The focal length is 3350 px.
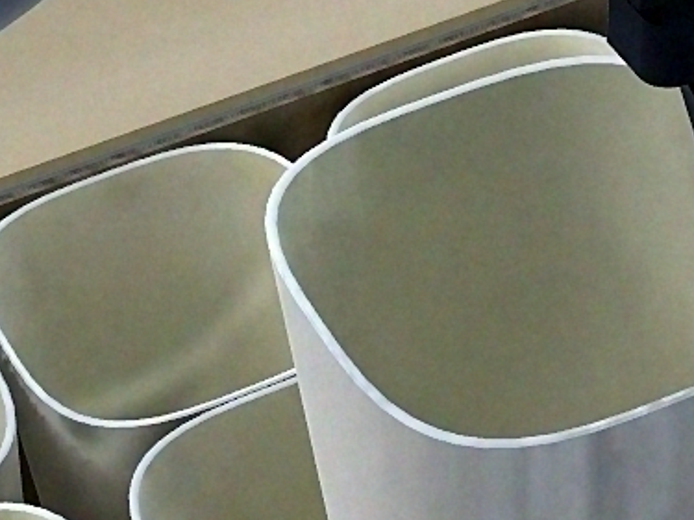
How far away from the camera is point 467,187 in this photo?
28.99 inches

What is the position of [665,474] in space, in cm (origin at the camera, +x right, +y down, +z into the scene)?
(6.3, 4.2, 66.1)

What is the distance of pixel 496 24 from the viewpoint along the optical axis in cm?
103.8

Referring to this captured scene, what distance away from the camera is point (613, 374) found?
777 mm

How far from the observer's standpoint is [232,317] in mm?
1047

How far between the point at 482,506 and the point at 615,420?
3.3 cm

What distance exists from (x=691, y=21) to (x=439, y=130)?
113mm

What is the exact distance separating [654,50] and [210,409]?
1.069 feet

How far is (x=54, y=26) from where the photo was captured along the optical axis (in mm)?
1143

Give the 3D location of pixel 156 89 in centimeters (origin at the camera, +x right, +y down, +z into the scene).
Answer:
(-5.9, -5.3, 104.0)

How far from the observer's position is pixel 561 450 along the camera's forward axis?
25.34 inches

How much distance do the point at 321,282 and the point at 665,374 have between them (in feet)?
0.306

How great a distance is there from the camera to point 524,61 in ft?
3.413

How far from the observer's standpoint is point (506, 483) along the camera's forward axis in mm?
649

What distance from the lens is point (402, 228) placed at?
0.734 m

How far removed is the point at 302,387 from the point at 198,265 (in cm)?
33.0

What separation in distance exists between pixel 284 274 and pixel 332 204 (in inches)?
1.63

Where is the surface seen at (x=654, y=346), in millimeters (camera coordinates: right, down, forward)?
(70, 20, 767)
